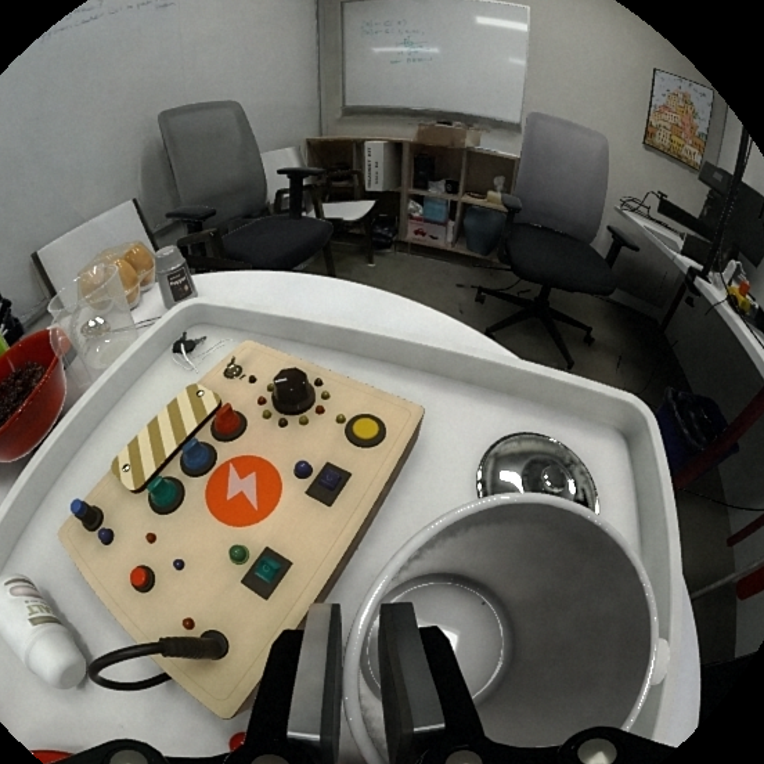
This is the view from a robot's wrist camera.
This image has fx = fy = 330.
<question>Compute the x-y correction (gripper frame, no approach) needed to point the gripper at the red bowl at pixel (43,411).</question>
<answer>left by 10.4 in and up by 1.4 in</answer>
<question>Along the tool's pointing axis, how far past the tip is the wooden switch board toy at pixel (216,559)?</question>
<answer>2.5 in</answer>
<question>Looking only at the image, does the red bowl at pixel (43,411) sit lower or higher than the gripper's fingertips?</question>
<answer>higher</answer>
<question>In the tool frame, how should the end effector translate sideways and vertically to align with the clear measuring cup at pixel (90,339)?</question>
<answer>left by 9.6 in and up by 3.8 in</answer>
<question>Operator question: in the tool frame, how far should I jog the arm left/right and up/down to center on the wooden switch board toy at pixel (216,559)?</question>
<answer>left by 2.5 in and down by 1.0 in</answer>
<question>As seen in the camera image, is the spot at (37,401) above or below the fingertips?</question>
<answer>above</answer>
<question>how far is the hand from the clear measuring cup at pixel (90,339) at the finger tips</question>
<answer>12.5 in</answer>
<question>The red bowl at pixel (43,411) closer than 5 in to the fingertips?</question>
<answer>no</answer>
